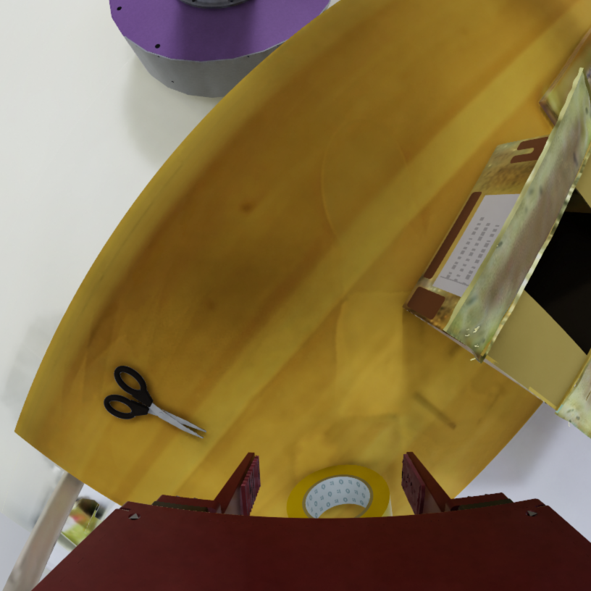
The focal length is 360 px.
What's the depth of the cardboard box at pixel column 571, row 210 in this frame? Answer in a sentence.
I'd estimate 36cm.

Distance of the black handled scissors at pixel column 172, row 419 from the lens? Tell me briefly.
Estimated at 38cm.

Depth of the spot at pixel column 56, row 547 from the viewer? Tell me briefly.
Roughly 56cm from the viewpoint.

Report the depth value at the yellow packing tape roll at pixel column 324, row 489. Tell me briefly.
40cm or so.

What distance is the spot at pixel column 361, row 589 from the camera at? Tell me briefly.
Estimated at 7cm.

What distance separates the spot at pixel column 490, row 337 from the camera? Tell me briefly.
Depth: 24cm.

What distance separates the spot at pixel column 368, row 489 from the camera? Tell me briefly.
Depth: 37cm.

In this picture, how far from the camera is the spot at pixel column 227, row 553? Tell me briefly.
Depth: 9cm.

